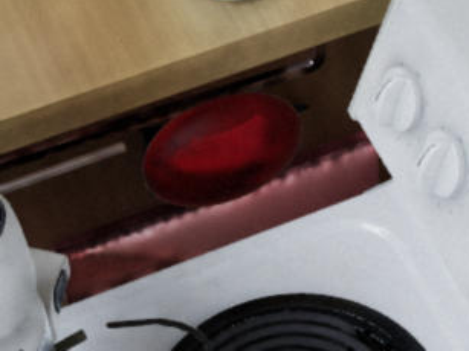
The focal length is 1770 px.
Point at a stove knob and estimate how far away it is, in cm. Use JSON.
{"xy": [397, 115], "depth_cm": 137.0}
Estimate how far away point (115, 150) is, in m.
1.669
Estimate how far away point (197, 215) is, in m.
1.922
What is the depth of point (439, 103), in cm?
133.8
